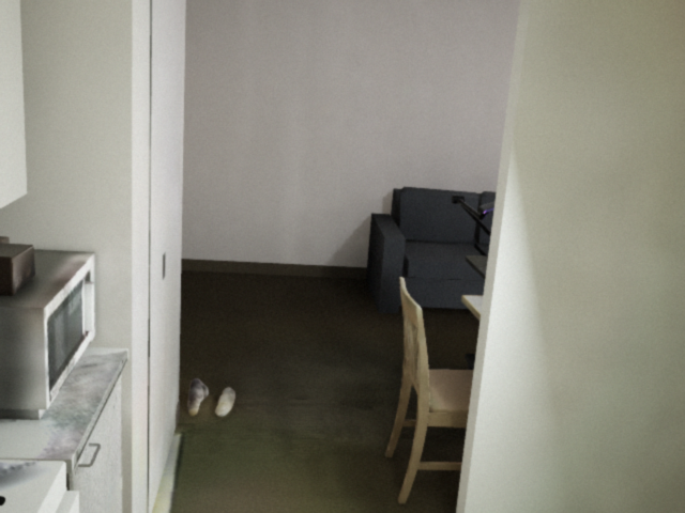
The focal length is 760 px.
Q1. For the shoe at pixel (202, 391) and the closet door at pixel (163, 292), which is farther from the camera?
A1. the shoe

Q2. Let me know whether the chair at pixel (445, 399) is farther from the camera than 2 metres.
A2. yep

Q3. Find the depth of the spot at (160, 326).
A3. 3.0 metres

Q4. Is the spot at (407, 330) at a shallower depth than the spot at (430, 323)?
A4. yep

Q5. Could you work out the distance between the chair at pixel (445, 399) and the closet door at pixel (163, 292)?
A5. 1.3 metres

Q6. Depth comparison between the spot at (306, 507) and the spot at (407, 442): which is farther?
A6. the spot at (407, 442)

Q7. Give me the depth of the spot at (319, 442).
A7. 3.7 metres

